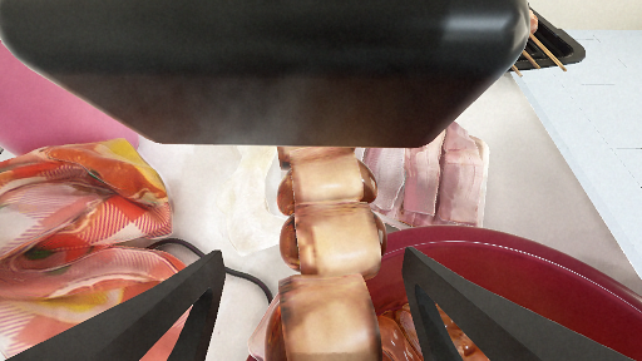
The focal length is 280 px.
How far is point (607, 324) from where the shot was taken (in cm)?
17.6

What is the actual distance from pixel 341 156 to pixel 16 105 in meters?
0.294

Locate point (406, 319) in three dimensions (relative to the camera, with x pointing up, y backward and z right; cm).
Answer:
(-11.3, -22.6, 7.0)

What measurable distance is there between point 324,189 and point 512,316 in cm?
7.3

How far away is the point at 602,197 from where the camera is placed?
4.457 ft

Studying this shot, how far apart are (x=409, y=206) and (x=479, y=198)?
77 millimetres

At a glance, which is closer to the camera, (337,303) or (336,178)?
(337,303)

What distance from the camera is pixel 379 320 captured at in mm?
229

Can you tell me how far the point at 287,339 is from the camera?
0.085m

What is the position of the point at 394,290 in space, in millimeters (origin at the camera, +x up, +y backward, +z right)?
(-89, -225, 60)

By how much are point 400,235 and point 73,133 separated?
326 mm

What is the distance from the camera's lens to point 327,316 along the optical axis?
0.087 m

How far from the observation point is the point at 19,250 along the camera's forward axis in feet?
0.670

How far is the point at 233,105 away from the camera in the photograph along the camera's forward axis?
2.7cm

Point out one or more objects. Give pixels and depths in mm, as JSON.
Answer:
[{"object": "thin black power cord", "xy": [250, 277], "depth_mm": 264}, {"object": "white foam bacon tray", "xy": [480, 144], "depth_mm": 341}, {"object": "translucent plastic wrap", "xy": [245, 231], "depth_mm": 266}]

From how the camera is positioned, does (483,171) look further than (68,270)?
Yes

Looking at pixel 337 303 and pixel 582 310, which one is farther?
pixel 582 310

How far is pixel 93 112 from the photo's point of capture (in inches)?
11.26
